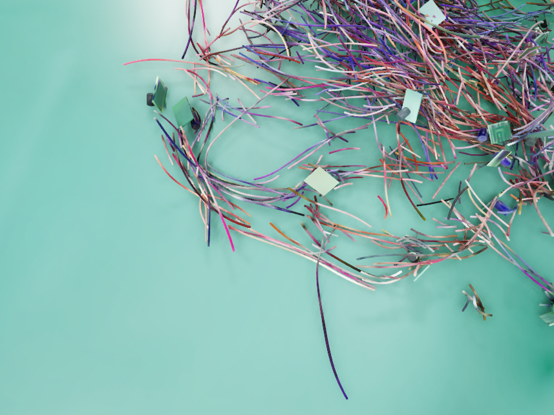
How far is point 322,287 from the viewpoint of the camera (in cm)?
28.2

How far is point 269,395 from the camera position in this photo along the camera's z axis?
25.1 cm

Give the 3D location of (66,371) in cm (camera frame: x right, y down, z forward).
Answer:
(-13.3, 10.4, 23.9)

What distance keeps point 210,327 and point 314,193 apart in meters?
0.128

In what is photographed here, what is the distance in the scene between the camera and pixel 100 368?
9.54 inches

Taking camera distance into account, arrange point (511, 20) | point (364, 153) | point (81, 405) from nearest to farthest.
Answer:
point (81, 405), point (364, 153), point (511, 20)

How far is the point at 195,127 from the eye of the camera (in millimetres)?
307

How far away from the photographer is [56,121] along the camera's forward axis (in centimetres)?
30.2

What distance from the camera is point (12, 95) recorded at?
0.305 meters

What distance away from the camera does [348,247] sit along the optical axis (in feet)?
0.973

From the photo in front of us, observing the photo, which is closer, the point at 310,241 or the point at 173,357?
the point at 173,357

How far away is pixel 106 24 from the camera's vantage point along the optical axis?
1.127ft

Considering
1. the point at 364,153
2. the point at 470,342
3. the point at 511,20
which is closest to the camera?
the point at 470,342

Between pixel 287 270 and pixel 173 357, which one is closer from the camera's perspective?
pixel 173 357

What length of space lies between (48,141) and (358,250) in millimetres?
251

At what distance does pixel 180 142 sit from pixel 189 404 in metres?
0.188

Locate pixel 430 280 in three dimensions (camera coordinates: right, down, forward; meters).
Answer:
(0.113, 0.054, 0.296)

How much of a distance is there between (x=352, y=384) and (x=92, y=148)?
0.256 meters

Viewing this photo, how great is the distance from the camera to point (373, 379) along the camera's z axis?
0.865 feet

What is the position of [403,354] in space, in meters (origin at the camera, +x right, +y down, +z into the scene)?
(0.087, 0.102, 0.273)

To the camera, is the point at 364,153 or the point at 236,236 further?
the point at 364,153

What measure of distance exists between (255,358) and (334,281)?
7.8 centimetres

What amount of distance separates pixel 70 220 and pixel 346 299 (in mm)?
206
